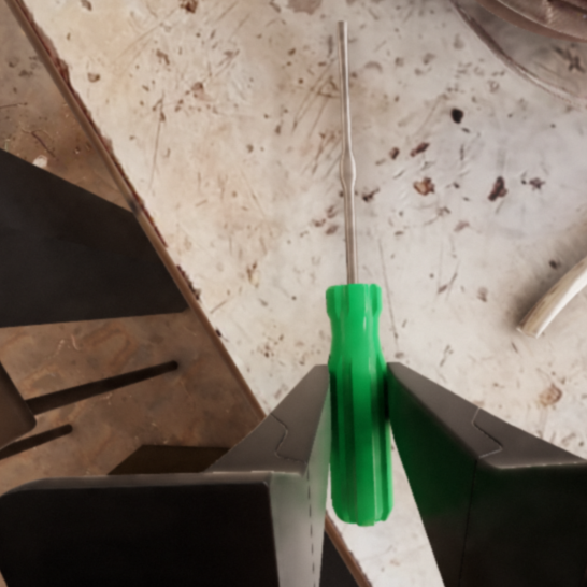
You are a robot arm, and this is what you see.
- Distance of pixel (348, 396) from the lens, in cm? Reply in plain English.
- Relative to the camera, pixel (348, 396) sits at a depth of 9.8 centimetres.
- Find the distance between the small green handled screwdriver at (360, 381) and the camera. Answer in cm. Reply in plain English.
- In this image, the depth of the small green handled screwdriver at (360, 381) is roughly 9.6 centimetres.
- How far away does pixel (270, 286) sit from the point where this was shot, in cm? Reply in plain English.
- From the viewpoint of this photo, pixel (270, 286) is 13.9 centimetres away.
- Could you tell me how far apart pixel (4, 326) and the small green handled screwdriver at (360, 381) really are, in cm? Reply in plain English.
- The real-world distance between pixel (4, 326) and the small green handled screwdriver at (360, 381) is approximately 48.7 centimetres.
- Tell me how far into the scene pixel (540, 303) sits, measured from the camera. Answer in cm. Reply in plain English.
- The distance between the camera and pixel (540, 303) comes out to 12.7 centimetres.
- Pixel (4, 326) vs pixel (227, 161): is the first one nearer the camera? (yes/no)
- No
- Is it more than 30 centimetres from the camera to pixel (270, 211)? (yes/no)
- No
